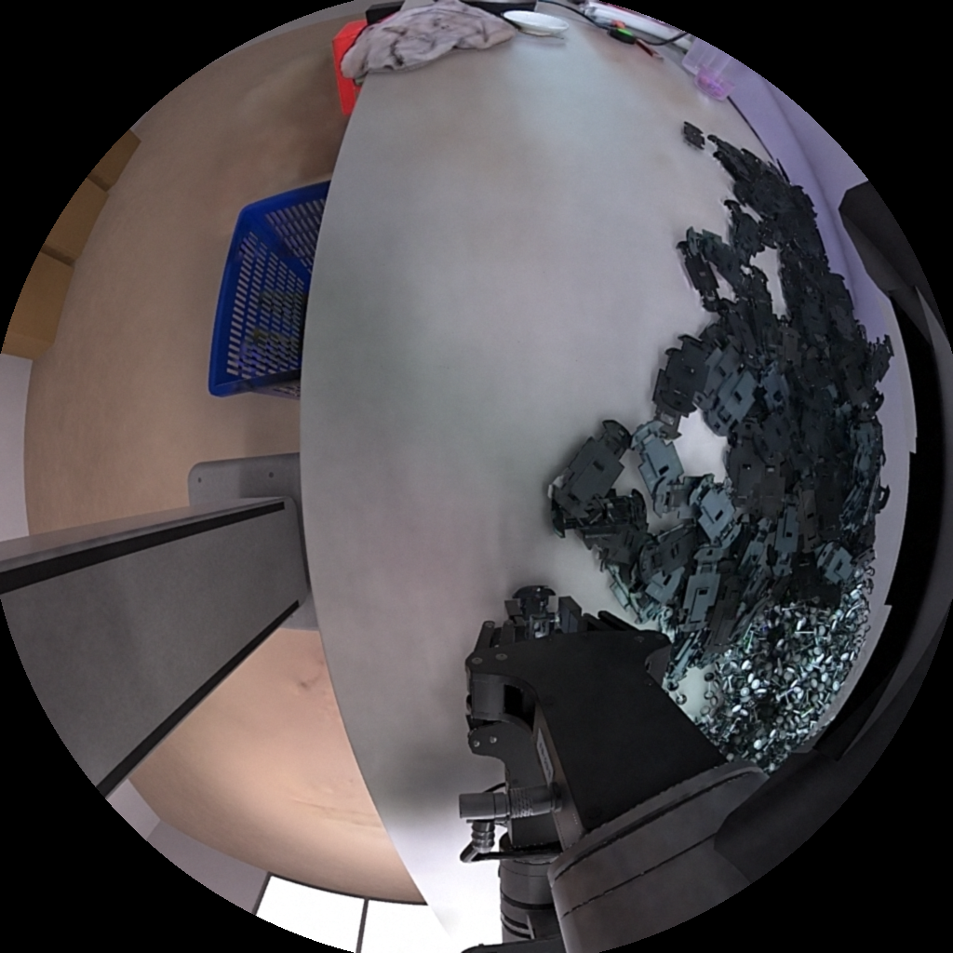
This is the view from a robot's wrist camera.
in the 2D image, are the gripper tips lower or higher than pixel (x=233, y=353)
lower
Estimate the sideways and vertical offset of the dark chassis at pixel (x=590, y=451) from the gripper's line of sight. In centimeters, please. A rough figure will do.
3 right and 9 up
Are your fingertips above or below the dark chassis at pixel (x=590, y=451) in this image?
below
